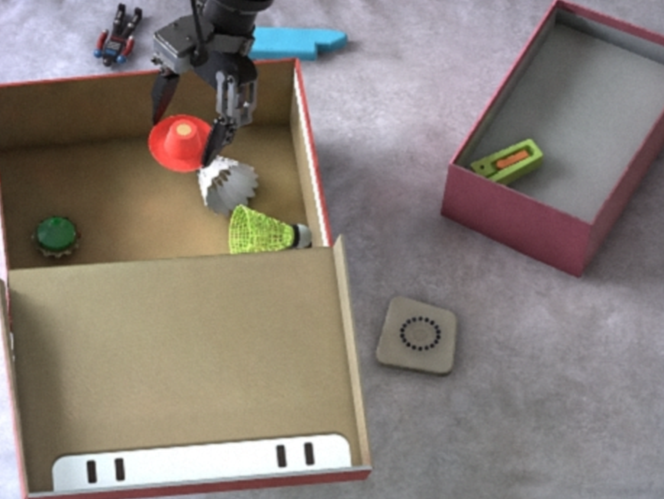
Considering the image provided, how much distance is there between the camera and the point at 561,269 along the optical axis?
2.96 metres

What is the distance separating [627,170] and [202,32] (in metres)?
0.49

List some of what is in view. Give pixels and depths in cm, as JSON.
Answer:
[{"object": "yellow-green shuttlecock", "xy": [293, 232], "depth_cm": 294.2}, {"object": "pink box", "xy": [600, 77], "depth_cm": 306.0}, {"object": "red toy hat", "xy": [187, 150], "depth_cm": 285.3}, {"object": "lime green toy", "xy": [506, 173], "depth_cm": 295.8}]

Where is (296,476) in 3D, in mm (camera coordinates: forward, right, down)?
(2707, -33, 208)

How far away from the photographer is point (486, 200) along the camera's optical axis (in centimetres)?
294.7

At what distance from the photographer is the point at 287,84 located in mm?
2987

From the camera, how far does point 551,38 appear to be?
121.61 inches

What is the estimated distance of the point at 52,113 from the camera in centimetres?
296.8

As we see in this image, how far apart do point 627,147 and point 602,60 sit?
11.7 centimetres

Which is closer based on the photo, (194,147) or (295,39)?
(194,147)

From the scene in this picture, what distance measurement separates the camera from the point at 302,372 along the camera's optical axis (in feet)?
9.11

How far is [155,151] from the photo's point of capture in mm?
2865

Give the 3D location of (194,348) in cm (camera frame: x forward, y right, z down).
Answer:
(277.8, -12.9, 9.3)

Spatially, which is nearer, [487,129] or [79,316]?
[79,316]

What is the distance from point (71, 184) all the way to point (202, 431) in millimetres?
364

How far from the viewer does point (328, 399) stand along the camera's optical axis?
108.97 inches

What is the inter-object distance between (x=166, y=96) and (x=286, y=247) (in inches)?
8.36
